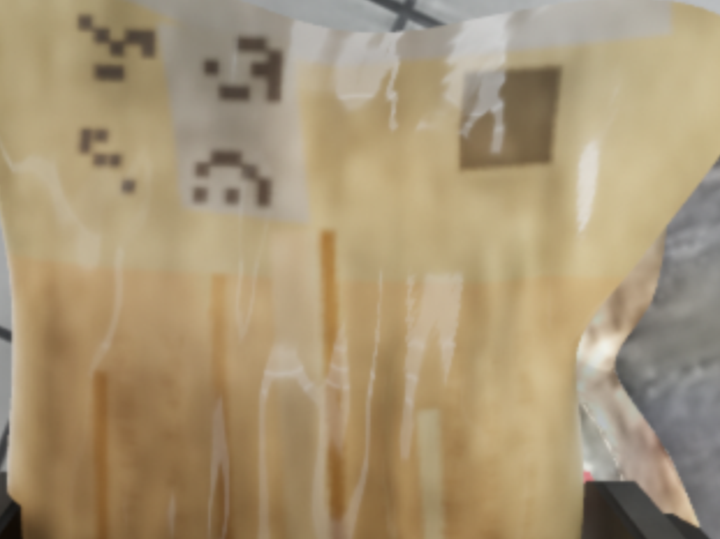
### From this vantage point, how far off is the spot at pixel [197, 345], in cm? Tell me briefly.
Close to 11.7 cm.

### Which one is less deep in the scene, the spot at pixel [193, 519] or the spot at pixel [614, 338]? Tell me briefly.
The spot at pixel [193, 519] is the nearer one.

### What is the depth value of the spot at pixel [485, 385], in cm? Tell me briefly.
The spot at pixel [485, 385] sits about 12.2 cm away.

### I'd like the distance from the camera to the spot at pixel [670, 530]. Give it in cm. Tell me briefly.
12.6 cm or so.

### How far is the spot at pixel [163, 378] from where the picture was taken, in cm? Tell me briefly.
11.7 cm, roughly.

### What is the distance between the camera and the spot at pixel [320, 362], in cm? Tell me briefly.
The camera is 11.7 cm from the spot at pixel [320, 362].

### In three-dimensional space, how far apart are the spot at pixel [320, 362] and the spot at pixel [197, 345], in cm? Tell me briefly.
Best guess: 1.5 cm.

